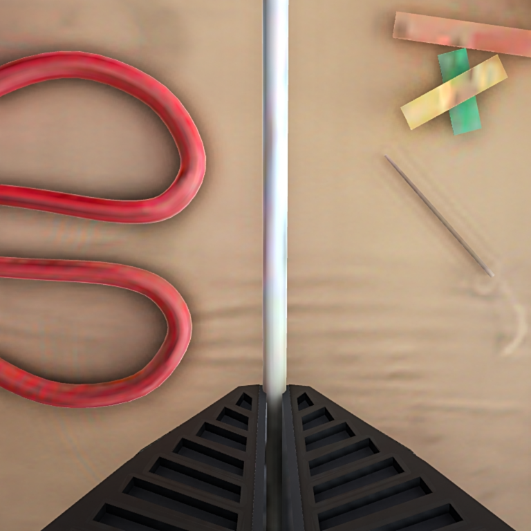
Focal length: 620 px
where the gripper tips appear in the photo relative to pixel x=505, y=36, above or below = below
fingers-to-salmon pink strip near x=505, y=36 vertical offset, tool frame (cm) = 7 up
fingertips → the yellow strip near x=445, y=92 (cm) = 10
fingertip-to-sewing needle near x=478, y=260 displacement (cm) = 5 right, 1 up, 7 forward
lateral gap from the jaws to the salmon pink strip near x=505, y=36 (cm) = 6 right
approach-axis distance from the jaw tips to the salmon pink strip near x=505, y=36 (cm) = 7
